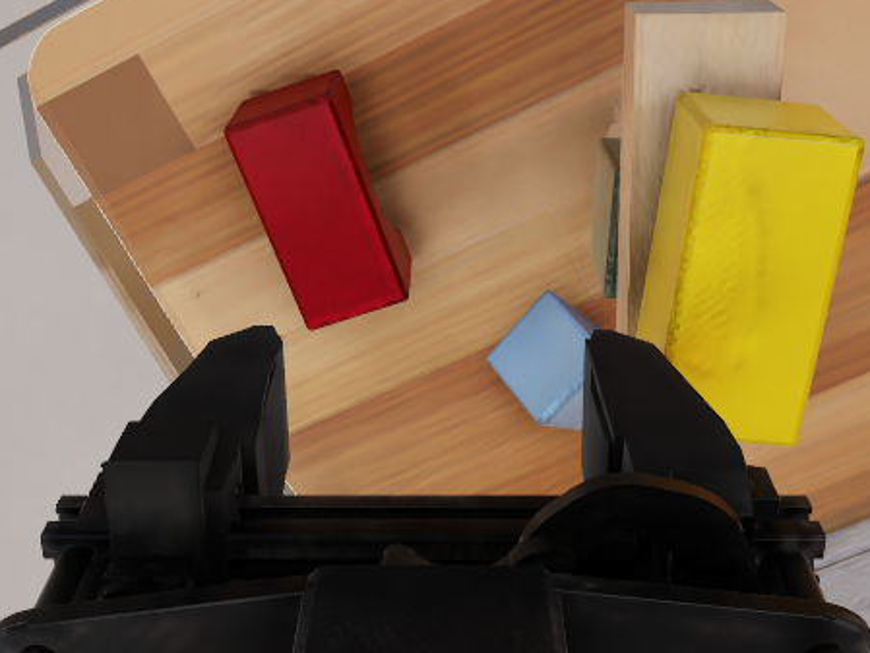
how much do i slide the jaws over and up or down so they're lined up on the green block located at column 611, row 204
right by 3.7 centimetres and up by 0.7 centimetres
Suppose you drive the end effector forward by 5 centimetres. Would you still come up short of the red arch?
yes
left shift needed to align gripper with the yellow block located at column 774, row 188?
no
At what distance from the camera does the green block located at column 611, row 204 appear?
approx. 26.2 centimetres
